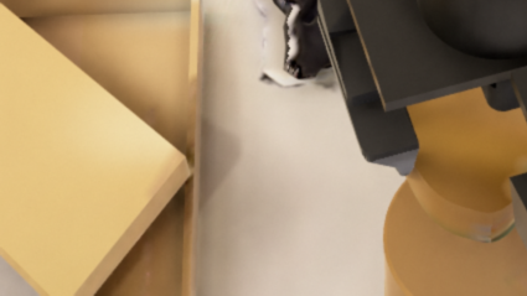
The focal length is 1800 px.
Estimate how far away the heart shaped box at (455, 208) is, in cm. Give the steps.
Physical size ≈ 4.2 cm
Endpoints: (413, 192), (511, 229)
Size in the image = √((511 − 413)² + (229 − 192)²) = 105 px
Distance from the camera = focal length × physical size / size in the image = 1800 × 4.2 / 105 = 72.0 cm
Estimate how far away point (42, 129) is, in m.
0.857
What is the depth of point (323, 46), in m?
0.906
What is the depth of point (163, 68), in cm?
91.8
